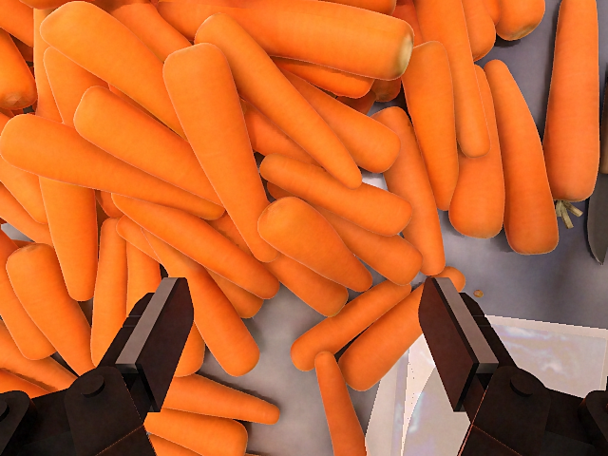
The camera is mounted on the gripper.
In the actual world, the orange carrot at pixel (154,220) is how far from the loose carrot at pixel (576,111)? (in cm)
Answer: 39 cm
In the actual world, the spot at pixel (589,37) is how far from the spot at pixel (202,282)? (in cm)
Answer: 42 cm
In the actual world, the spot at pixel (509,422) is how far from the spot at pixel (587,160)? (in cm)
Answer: 32 cm
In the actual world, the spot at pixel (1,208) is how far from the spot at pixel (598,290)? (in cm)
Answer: 61 cm
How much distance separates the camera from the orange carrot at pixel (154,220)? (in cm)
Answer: 30 cm
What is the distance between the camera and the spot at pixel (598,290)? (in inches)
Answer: 14 in
